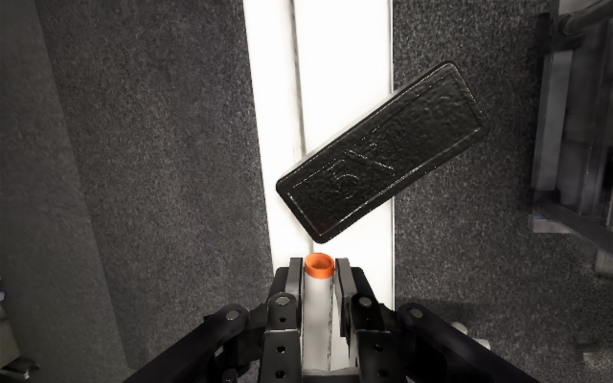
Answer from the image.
The camera is separated from the orange capped marker near (316,296) by 5.9 in.
The camera is separated from point (180,234) by 50.5 in.
The camera is separated from the black whiteboard eraser near (357,177) by 6.6 in.
The camera is separated from point (208,152) by 44.9 in.
The camera is separated from point (193,178) by 46.9 in.
